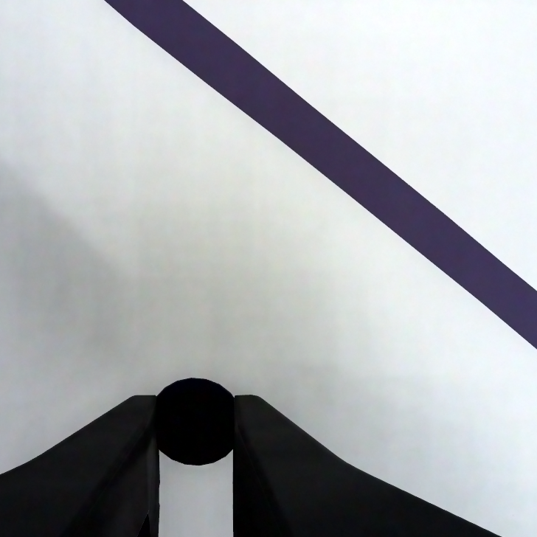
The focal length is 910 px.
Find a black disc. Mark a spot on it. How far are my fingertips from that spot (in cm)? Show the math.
Where the fingertips would meet: at (196, 444), depth ≈ 10.5 cm
Black disc: at (201, 415), depth ≈ 10.0 cm
Forward = object depth − fingertip depth = 10.0 − 10.5 = -0.5 cm
Right of the fingertips ≈ 0.1 cm
Down from the fingertips ≈ -0.4 cm
Straight-line distance = √(forward² + right² + down²) = √((-0.5)² + 0.1² + (-0.4)²) = 0.6 cm
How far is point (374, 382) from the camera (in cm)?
13.4
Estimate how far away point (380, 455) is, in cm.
13.7
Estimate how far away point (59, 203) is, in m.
0.127
